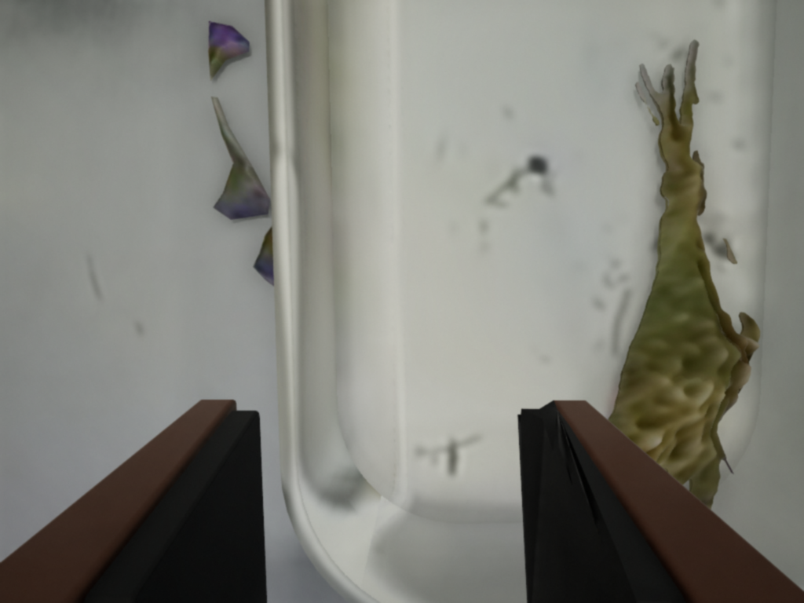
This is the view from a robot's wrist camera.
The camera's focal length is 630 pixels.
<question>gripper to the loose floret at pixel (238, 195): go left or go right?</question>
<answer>Left!</answer>
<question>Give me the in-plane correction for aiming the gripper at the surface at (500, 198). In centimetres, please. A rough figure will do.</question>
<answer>The offset is 3 centimeters right and 4 centimeters up.</answer>
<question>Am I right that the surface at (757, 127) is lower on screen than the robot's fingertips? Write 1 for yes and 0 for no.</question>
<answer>0.</answer>
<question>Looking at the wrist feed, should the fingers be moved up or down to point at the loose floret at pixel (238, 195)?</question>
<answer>The answer is up.</answer>
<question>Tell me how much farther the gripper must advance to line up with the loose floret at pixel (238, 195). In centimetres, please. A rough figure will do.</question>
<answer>Estimated 14 centimeters.</answer>
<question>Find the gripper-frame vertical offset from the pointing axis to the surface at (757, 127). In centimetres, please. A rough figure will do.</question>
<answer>Go 6 centimeters up.</answer>
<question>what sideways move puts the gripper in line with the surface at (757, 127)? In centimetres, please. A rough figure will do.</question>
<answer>12 centimeters right, more or less.</answer>
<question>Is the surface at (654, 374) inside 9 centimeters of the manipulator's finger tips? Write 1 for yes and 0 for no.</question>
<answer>0</answer>
